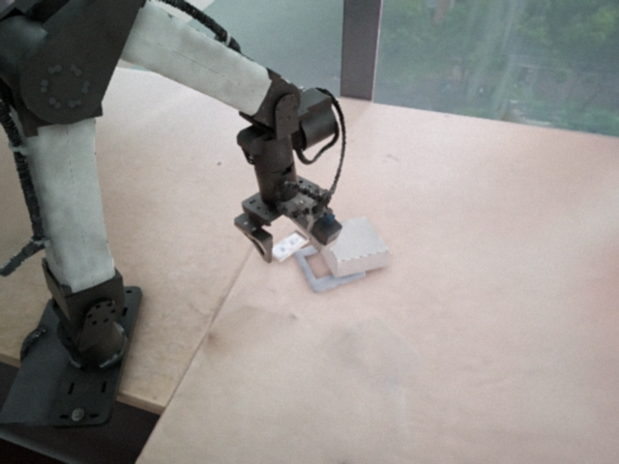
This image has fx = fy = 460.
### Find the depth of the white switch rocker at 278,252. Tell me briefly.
It's roughly 28.9 in from the lens.

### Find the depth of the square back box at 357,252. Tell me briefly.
It's roughly 26.7 in from the lens.

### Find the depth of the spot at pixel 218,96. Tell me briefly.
It's roughly 19.3 in from the lens.

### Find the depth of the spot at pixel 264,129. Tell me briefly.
It's roughly 22.7 in from the lens.

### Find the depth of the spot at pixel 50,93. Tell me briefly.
It's roughly 14.0 in from the lens.

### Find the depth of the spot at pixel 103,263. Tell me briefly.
It's roughly 19.7 in from the lens.

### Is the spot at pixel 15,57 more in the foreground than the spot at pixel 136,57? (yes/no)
Yes

